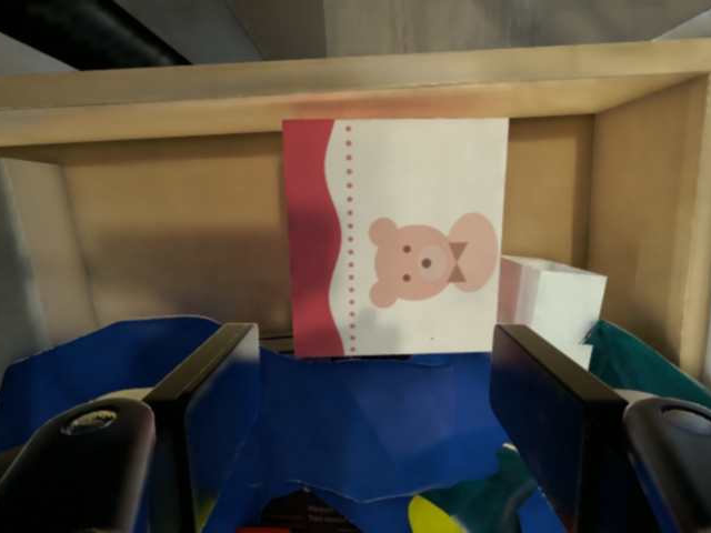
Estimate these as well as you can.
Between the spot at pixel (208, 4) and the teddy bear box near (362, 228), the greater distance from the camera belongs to the spot at pixel (208, 4).
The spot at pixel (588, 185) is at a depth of 10.2 in.
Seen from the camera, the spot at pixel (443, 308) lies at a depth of 8.1 in.
